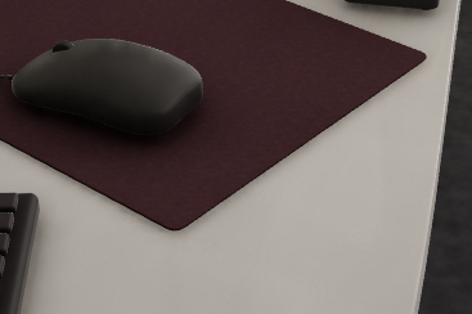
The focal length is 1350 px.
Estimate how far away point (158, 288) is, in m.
0.730
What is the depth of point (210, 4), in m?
1.006
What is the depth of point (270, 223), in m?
0.775
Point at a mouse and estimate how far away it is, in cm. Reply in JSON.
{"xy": [131, 85], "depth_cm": 84.4}
